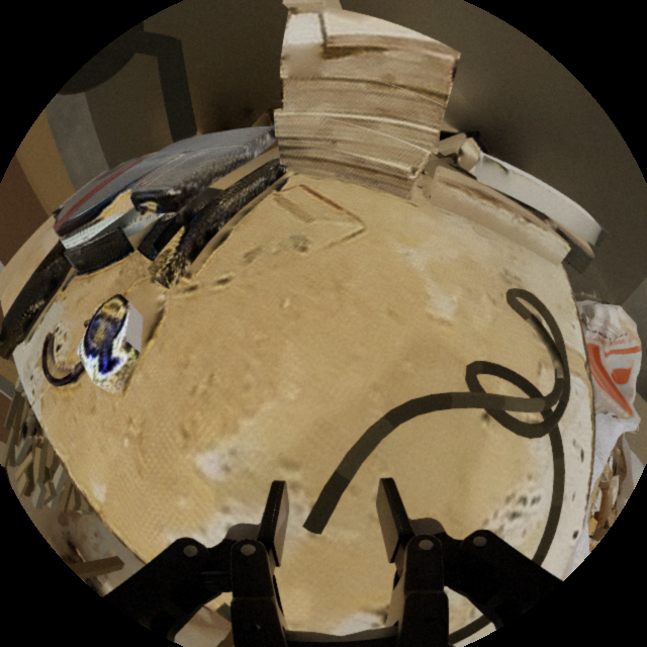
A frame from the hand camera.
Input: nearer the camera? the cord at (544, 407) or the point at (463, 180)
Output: cord at (544, 407)
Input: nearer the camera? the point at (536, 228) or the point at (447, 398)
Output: point at (447, 398)
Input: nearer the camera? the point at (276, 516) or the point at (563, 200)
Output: point at (276, 516)
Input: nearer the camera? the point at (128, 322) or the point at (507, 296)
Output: point at (128, 322)
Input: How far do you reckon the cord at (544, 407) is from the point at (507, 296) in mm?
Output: 107
